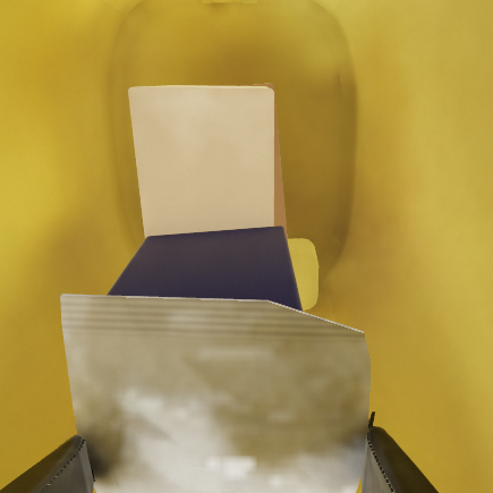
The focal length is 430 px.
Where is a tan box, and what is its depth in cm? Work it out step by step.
Pixel: (188, 129)
Endpoints: (200, 86), (213, 230)
Apparent size = sqrt((213 - 200)**2 + (230 - 86)**2) = 145 px
True size ~ 5.9 cm
Depth = focal length * true size / apparent size = 430 * 5.9 / 145 = 17.5 cm
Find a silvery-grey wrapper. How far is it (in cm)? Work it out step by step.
Pixel: (290, 388)
Endpoints: (73, 413), (369, 413)
Apparent size = 369 - 73 = 296 px
True size ~ 6.1 cm
Depth = focal length * true size / apparent size = 430 * 6.1 / 296 = 8.9 cm
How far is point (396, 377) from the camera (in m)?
0.209
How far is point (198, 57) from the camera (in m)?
0.306
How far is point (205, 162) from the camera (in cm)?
17.9
